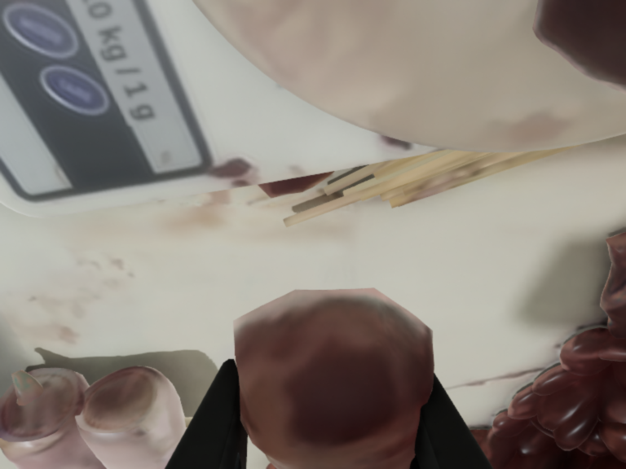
### From this vantage point, how far off is the skewer near 521,160? No need to be exact.
Around 0.19m.

### how far is it the skewer near 521,160 to the spot at pixel 277,427
No need to be exact.
Around 0.12m.

### Which of the spot at pixel 277,427 and the spot at pixel 233,111 is the camera farther from?
The spot at pixel 233,111.

### What's the depth to the spot at pixel 545,89? No need to be exact.
Around 0.14m.

### What's the distance from my viewpoint to the spot at pixel 464,117? No need to be exact.
Around 0.14m.

### How far is the spot at pixel 203,72 from me, looking through this camera? No need to be exact.
Around 0.15m.

